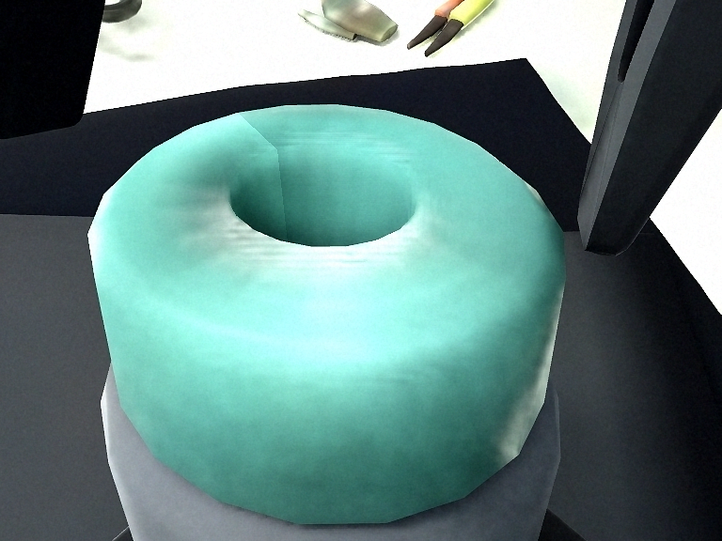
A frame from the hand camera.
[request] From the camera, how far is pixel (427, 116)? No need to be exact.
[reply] about 35 centimeters
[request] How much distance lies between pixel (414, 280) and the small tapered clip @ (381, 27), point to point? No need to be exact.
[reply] about 41 centimeters
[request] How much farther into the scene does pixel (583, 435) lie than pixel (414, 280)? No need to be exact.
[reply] about 19 centimeters
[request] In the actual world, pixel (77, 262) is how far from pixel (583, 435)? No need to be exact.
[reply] about 22 centimeters
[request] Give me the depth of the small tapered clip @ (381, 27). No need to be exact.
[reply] about 42 centimeters
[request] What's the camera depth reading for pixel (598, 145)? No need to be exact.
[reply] about 6 centimeters
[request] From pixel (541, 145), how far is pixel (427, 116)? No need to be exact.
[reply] about 6 centimeters
